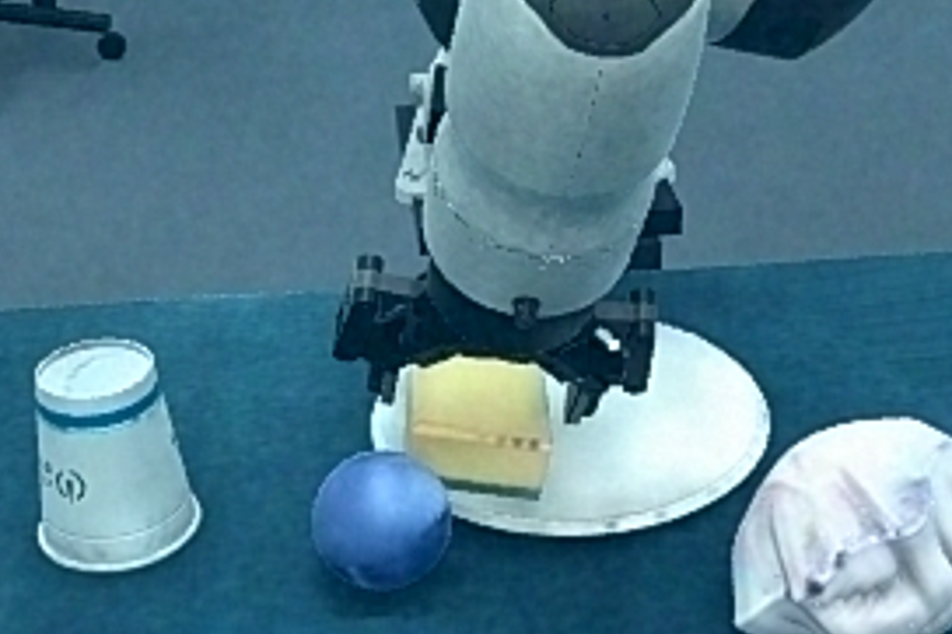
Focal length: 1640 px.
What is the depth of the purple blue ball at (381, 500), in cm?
72.0
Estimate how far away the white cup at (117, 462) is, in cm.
75.3
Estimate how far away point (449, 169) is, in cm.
61.4
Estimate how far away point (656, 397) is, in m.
0.885
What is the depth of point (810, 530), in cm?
64.7
